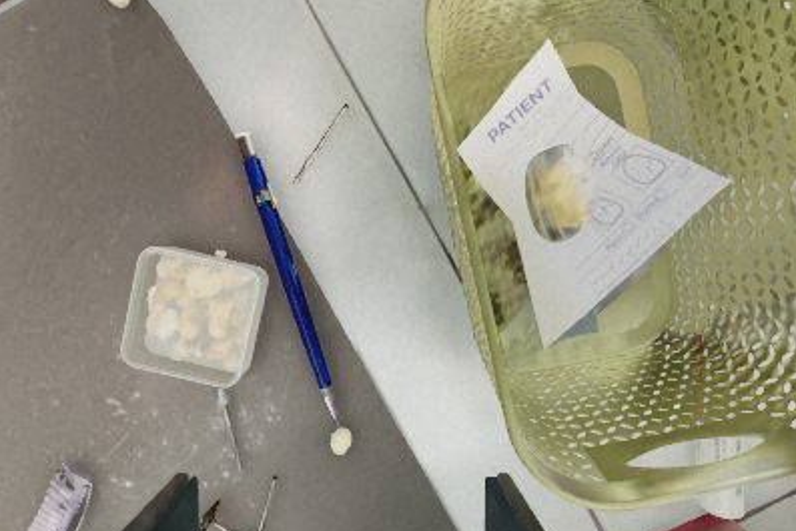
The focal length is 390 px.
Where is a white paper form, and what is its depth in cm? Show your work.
Position in the image: (582, 267)
Edges: (492, 108), (639, 266)
Size in the image = sqrt((639 - 492)^2 + (266 - 108)^2) = 216 px
Actual size: about 9.5 cm
Depth = focal length * actual size / size in the image = 390 * 9.5 / 216 = 17.2 cm
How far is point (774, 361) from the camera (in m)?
0.14
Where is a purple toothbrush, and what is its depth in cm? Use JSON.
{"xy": [69, 483], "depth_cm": 18.8}
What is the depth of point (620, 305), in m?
0.19
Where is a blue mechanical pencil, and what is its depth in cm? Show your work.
Position in the image: (295, 287)
Edges: (250, 158), (336, 418)
Size in the image = sqrt((336 - 250)^2 + (418 - 158)^2) = 274 px
Actual size: about 13.0 cm
Depth = focal length * actual size / size in the image = 390 * 13.0 / 274 = 18.5 cm
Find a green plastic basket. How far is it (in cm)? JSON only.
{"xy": [482, 277], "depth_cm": 10.8}
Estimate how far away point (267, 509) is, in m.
0.20
